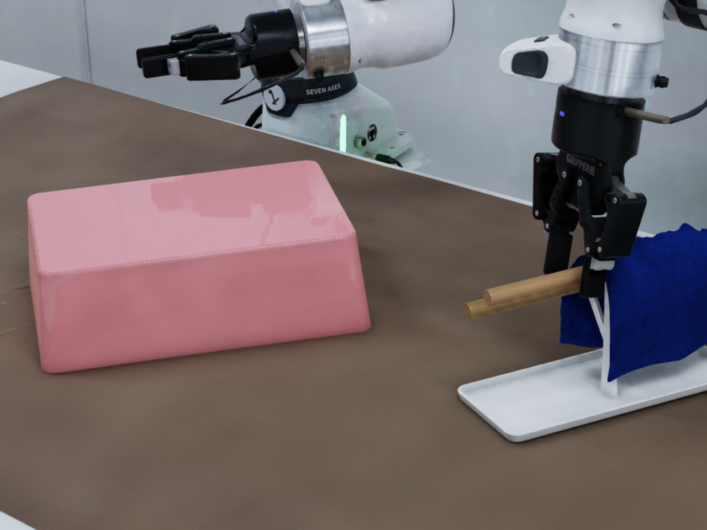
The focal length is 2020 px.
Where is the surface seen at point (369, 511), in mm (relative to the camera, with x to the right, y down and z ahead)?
(13, 202, 1660)

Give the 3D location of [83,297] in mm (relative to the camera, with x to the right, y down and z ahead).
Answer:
(-256, 31, 1914)

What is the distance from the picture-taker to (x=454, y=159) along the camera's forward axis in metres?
3.142

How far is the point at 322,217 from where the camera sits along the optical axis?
199.4cm

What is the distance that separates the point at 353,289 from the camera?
1965 mm

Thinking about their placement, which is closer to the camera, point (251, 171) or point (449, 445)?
point (449, 445)

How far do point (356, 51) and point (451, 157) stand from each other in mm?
912

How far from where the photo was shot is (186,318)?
6.369 ft

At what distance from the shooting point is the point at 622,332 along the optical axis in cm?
177.8

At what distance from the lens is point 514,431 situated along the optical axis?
5.792ft

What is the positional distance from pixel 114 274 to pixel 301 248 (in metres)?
0.180

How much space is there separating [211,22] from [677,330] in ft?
5.859

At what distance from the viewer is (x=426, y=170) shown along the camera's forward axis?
125.75 inches

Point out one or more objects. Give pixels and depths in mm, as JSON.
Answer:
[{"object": "pink box", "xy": [127, 305], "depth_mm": 1925}]

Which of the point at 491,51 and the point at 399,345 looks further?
the point at 491,51

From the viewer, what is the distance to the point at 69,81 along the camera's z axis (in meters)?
2.790

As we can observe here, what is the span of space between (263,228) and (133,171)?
0.503 m

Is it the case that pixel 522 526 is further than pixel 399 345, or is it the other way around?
pixel 399 345
